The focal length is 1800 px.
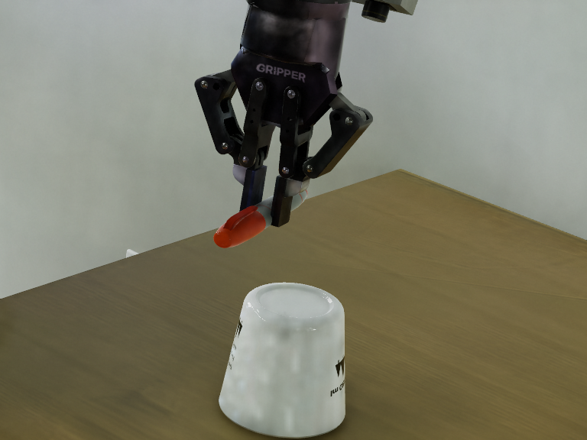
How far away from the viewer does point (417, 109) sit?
73.09 inches

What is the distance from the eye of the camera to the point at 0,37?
2258 mm

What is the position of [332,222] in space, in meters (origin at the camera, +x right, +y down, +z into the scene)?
(0.038, 0.003, 1.720)

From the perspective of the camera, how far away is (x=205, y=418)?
1330 millimetres

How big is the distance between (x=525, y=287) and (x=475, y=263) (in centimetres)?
6.0

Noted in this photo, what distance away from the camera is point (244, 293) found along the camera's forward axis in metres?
1.545

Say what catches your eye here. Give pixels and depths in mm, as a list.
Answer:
- white cup (281, 342): 1296 mm

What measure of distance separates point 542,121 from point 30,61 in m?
0.745

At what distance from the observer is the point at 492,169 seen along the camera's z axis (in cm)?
181.2

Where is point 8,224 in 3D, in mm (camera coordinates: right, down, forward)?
(-369, 6, 2331)

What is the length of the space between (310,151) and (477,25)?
270mm

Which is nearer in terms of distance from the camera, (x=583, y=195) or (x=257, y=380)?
(x=257, y=380)

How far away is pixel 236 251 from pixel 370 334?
0.617 feet

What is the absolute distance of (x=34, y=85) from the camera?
88.06 inches

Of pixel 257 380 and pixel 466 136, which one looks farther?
pixel 466 136

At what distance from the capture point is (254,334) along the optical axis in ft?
4.285

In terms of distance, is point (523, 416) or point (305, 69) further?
point (523, 416)

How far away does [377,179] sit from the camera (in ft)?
6.052
